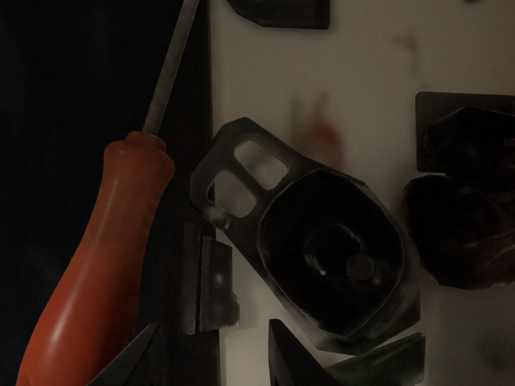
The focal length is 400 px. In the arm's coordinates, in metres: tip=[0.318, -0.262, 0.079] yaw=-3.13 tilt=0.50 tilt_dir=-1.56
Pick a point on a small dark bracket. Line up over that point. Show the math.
Small dark bracket: pixel (219, 287)
Where the gripper would land: (218, 319)
Offset right in the picture ≈ 0.001 m
Offset up in the picture ≈ 0.011 m
Picture right, in the arm's axes = (cos(yaw), sin(yaw)) = (cos(-3.13), sin(-3.13)) = (-1.000, -0.012)
Picture up, in the arm's axes = (-sin(yaw), cos(yaw)) = (0.012, -1.000)
Move = offset right · picture right + offset up · picture up = 0.001 · (-1.000, -0.012) + 0.011 · (0.012, -1.000) = (-0.001, -0.011) m
Goal = tip + move = (0.318, -0.262) + (-0.001, -0.011) = (0.317, -0.273) m
Length of the move = √((-0.001)² + (-0.011)²) = 0.011 m
Lined up already (within 0.02 m)? 0.011 < 0.02, so yes
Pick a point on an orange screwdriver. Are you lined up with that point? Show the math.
Orange screwdriver: pixel (92, 307)
Where the gripper would land: (218, 319)
Offset right in the picture ≈ -0.035 m
Offset up in the picture ≈ 0.009 m
Picture right, in the arm's axes = (cos(yaw), sin(yaw)) = (cos(-3.13), sin(-3.13)) = (-1.000, -0.012)
Picture up, in the arm's axes = (-sin(yaw), cos(yaw)) = (0.012, -1.000)
Move = offset right · picture right + offset up · picture up = -0.035 · (-1.000, -0.012) + 0.009 · (0.012, -1.000) = (0.035, -0.009) m
Goal = tip + move = (0.318, -0.262) + (0.035, -0.009) = (0.353, -0.271) m
Length of the move = √(0.035² + (-0.009)²) = 0.036 m
Lined up (within 0.02 m)? 0.036 ≥ 0.02, so no
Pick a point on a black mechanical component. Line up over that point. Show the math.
Black mechanical component: pixel (331, 231)
Where the gripper would land: (218, 319)
Offset right in the picture ≈ 0.036 m
Offset up in the picture ≈ 0.030 m
Picture right, in the arm's axes = (cos(yaw), sin(yaw)) = (cos(-3.13), sin(-3.13)) = (-1.000, -0.012)
Picture up, in the arm's axes = (-sin(yaw), cos(yaw)) = (0.012, -1.000)
Move = offset right · picture right + offset up · picture up = 0.036 · (-1.000, -0.012) + 0.030 · (0.012, -1.000) = (-0.036, -0.030) m
Goal = tip + move = (0.318, -0.262) + (-0.036, -0.030) = (0.282, -0.292) m
Length of the move = √((-0.036)² + (-0.030)²) = 0.047 m
Lined up already (within 0.02 m)? 0.047 ≥ 0.02, so no
